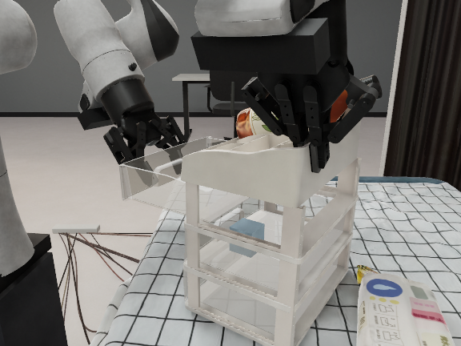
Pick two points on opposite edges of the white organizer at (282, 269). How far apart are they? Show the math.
Physical span: about 24.8 cm
Edges: (239, 137), (260, 343)
Span in the image = sqrt((260 - 239)^2 + (343 - 137)^2) = 207 px
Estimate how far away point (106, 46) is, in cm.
58.5
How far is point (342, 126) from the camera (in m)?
0.328
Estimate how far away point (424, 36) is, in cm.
108.9
